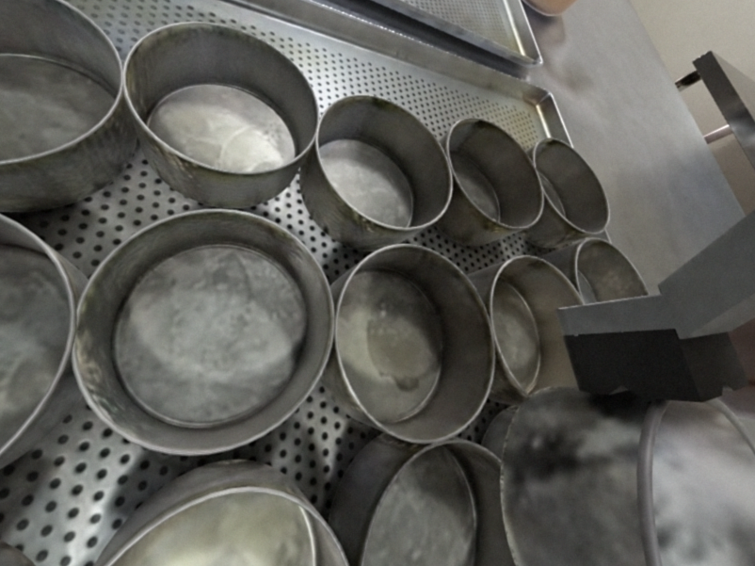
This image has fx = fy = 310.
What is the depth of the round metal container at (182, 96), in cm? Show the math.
Actual span ≈ 7.0 cm
Opposite edges: (171, 188), (254, 35)
Span in the image = √((254 - 171)² + (188 - 35)²) = 174 px
Distance from the camera = focal length × actual span / span in the image = 310 × 7.0 / 174 = 12.5 cm
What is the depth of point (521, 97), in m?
0.25
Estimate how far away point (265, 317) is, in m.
0.12
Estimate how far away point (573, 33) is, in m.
0.36
